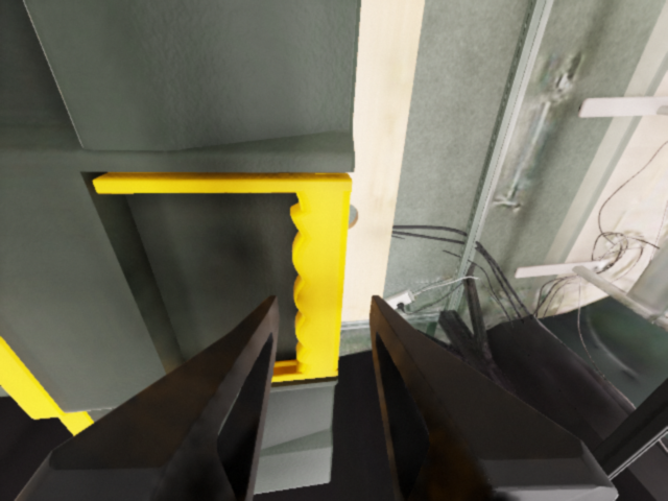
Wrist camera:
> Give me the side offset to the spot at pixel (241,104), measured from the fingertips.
Left by 0.9 inches.
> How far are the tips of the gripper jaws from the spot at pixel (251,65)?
3.4 inches.
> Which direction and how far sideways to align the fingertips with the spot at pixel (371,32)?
Right by 2.4 inches.
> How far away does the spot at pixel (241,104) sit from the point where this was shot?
3.2 inches.
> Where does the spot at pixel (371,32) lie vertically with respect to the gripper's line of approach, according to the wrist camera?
Up by 5.3 inches.
